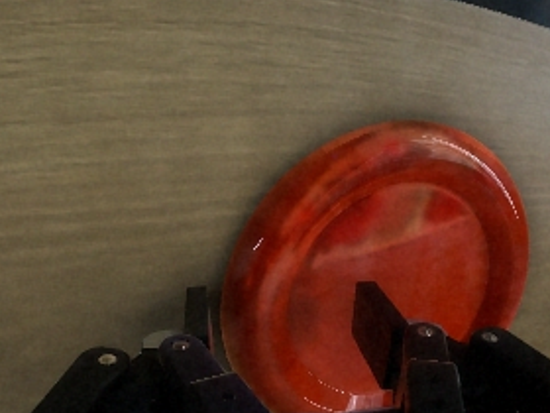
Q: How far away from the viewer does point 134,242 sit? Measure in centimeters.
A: 15.9 cm.
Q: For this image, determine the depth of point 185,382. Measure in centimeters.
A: 9.9 cm.
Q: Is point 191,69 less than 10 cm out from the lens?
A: Nope.
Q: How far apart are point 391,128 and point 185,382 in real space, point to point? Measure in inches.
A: 4.5 in.
